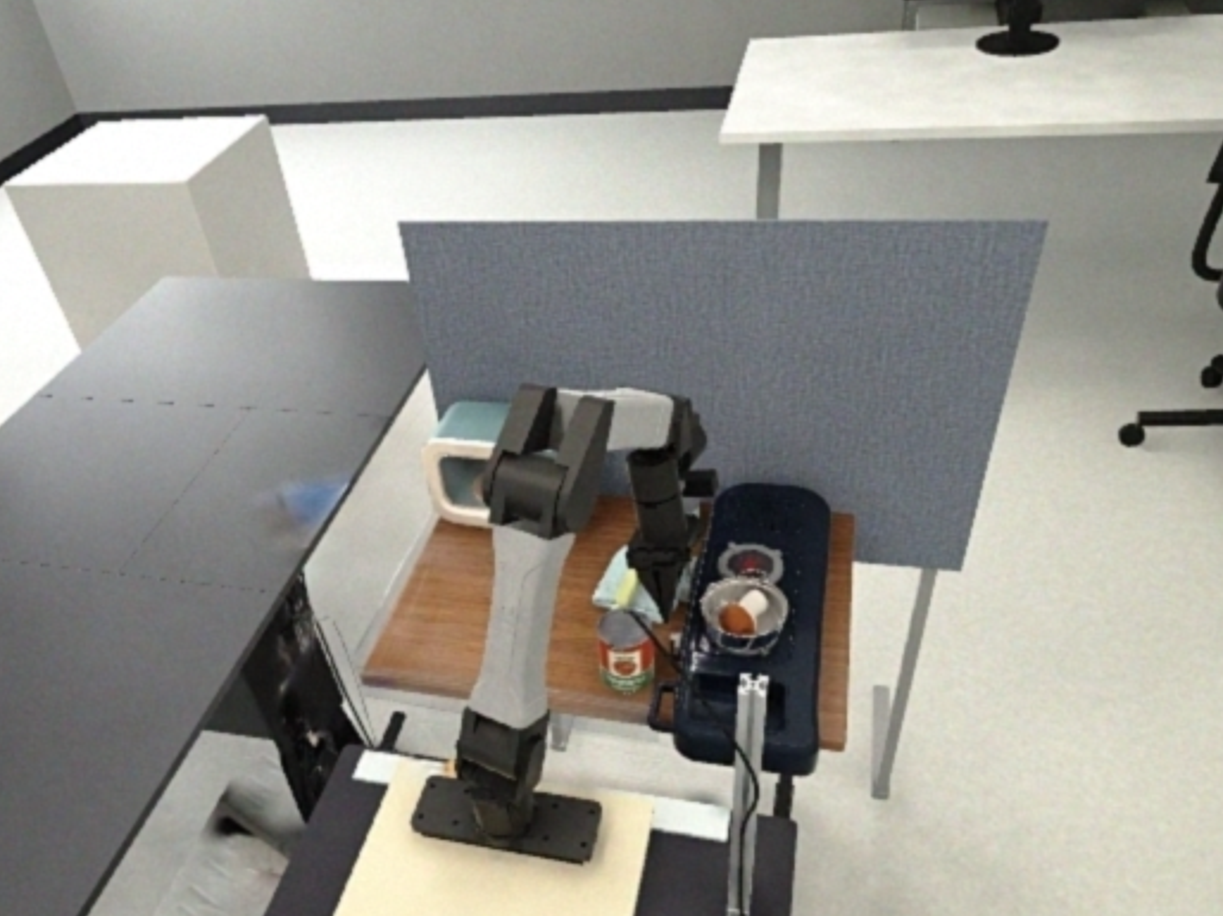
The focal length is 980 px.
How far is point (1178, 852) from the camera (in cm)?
166.0
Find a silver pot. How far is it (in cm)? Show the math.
Position in the image: (743, 586)
Opposite edges: (708, 630), (782, 593)
Size in the image = sqrt((782 - 708)^2 + (630 - 593)^2) = 83 px
Real size: about 10.3 cm
Depth = focal length * real size / size in the image = 980 * 10.3 / 83 = 121.6 cm
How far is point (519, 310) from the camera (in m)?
1.309
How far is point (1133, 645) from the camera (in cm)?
199.2
